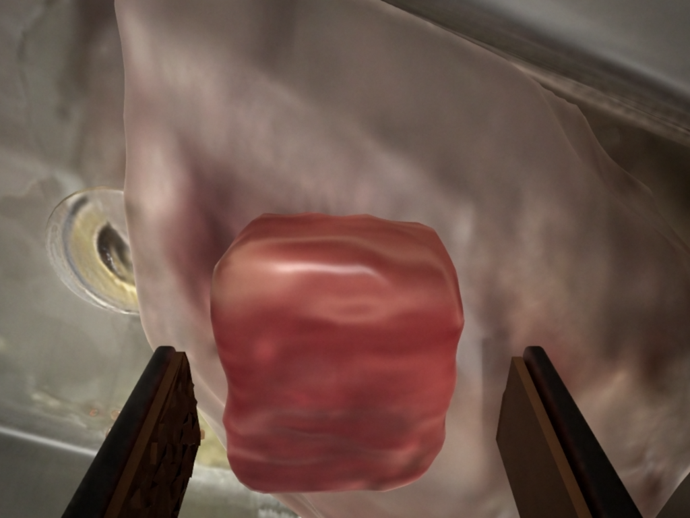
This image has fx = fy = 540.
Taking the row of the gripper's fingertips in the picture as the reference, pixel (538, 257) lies above it.
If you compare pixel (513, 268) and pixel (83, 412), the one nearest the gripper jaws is pixel (513, 268).
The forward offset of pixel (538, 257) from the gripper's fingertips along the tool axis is 4 centimeters.
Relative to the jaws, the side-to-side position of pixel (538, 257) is 5 centimeters to the right.
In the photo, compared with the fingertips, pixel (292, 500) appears lower.
